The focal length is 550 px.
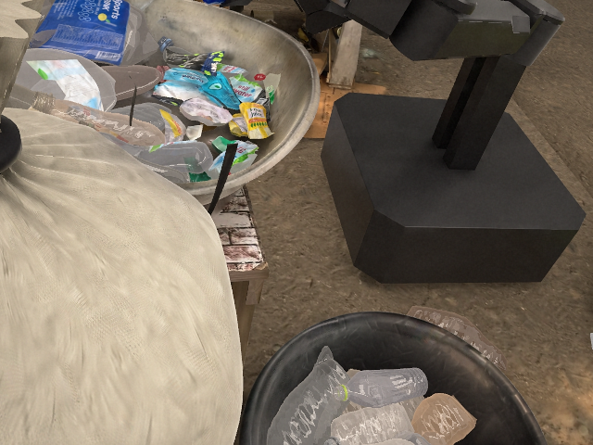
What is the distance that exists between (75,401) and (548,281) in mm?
1539

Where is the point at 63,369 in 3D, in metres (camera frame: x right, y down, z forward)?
(-0.150, 0.095, 0.356)

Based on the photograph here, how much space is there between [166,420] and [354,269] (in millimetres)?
1156

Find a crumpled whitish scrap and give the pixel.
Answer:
(208, 115)

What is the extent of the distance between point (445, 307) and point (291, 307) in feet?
1.374

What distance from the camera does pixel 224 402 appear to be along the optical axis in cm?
43.6

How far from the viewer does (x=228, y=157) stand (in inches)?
23.12

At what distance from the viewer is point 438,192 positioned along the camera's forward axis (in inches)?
56.32

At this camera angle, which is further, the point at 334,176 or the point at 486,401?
the point at 334,176

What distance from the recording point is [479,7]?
88.4cm

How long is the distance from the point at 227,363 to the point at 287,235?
3.689 feet

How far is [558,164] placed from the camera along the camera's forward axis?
2.103m

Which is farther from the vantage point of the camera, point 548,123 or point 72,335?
point 548,123

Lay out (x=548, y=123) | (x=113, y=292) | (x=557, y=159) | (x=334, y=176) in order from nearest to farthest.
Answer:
(x=113, y=292), (x=334, y=176), (x=557, y=159), (x=548, y=123)

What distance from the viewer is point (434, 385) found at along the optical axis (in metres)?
1.205

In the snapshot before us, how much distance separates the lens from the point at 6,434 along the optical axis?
1.092ft

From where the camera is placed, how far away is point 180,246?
1.535 feet

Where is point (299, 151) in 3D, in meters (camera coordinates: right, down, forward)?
(0.011, -0.241, 1.875)
